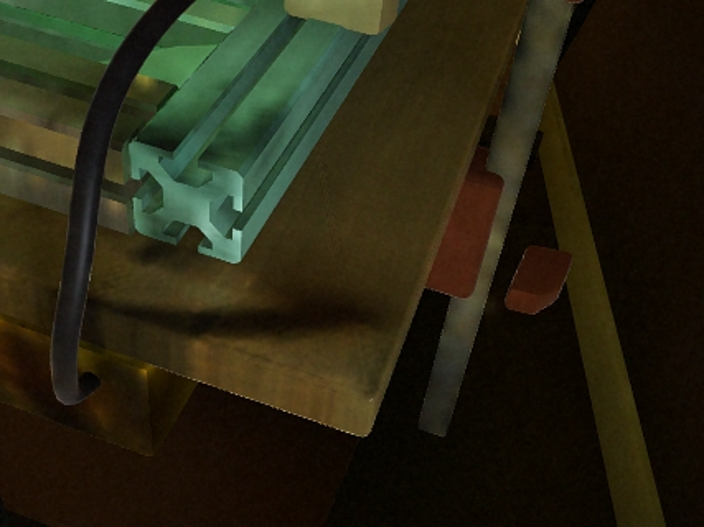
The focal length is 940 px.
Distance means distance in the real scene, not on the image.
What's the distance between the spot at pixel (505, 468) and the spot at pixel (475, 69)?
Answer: 83.7 centimeters.
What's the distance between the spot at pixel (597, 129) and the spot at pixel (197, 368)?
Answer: 118.1 centimeters.
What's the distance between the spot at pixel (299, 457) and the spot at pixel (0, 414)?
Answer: 32.7 centimeters.
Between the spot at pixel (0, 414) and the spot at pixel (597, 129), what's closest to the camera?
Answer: The spot at pixel (0, 414).
